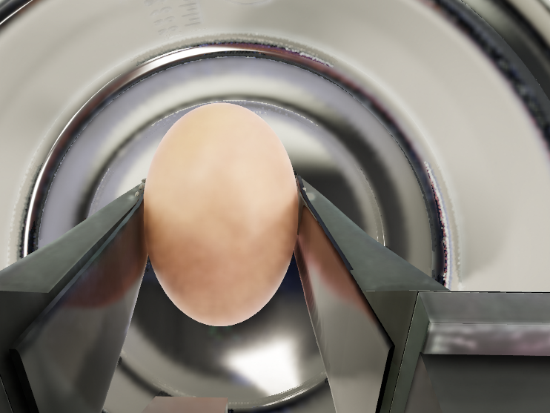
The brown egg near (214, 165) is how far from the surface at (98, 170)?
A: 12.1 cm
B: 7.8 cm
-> A
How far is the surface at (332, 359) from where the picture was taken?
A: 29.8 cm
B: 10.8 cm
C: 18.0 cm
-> B
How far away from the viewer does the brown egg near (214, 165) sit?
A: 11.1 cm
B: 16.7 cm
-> A
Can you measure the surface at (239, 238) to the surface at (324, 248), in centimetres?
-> 2.0 cm
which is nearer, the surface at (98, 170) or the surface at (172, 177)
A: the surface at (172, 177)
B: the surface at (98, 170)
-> A
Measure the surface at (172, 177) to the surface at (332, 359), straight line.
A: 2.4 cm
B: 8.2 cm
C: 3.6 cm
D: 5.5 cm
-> D
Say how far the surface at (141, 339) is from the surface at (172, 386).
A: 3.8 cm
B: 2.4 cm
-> B
